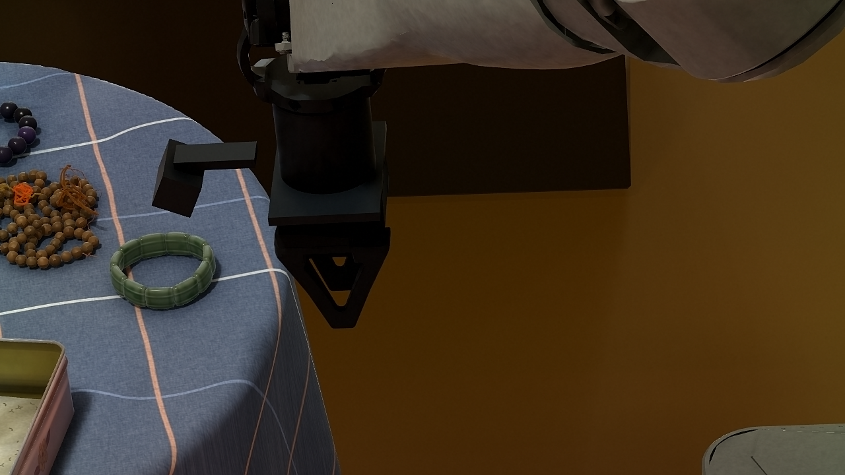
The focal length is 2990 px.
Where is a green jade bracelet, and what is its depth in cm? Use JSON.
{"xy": [136, 290], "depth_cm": 194.5}
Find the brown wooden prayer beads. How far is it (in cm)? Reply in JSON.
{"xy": [22, 220], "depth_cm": 202.4}
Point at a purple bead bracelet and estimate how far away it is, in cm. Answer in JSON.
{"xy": [6, 155], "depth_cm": 210.0}
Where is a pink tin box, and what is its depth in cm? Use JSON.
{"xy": [45, 373], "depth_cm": 186.4}
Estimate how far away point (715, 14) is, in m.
1.28
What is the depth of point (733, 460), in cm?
246.3
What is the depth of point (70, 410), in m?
1.86
